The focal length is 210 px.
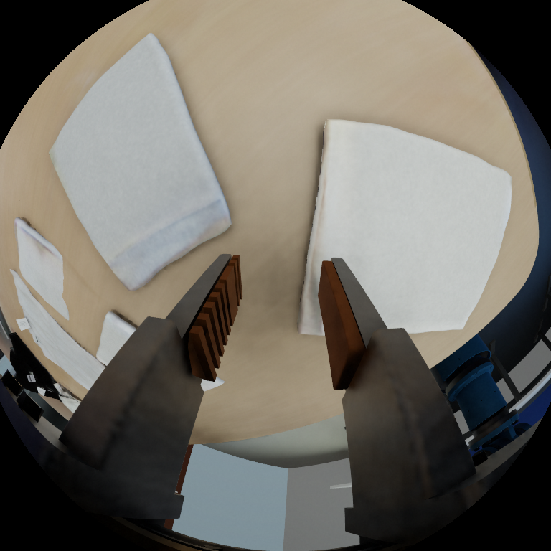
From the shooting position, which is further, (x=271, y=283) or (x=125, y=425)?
(x=271, y=283)

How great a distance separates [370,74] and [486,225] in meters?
0.128

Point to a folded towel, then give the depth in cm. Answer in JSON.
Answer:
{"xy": [43, 279], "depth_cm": 15.9}

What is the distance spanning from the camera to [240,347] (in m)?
0.175

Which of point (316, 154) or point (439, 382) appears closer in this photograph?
point (316, 154)

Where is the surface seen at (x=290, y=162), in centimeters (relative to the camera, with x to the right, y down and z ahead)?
(0.9, -6.2, 10.4)

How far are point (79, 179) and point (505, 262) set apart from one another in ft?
1.260

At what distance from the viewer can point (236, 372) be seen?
195 millimetres

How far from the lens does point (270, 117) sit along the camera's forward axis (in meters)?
0.091

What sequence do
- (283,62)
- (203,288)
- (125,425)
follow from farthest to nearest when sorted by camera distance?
(283,62) > (203,288) > (125,425)

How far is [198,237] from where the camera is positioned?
4.74 inches

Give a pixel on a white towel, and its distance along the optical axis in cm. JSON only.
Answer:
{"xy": [84, 370], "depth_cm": 27.0}

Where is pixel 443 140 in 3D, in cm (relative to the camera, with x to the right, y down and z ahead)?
(10.8, -8.7, 8.3)

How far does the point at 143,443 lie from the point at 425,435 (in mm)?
35

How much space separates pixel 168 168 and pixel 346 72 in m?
0.118

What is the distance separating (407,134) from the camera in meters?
0.078

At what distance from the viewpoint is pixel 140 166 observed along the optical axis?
0.318 feet

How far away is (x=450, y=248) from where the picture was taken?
107 mm

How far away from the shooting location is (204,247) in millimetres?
132
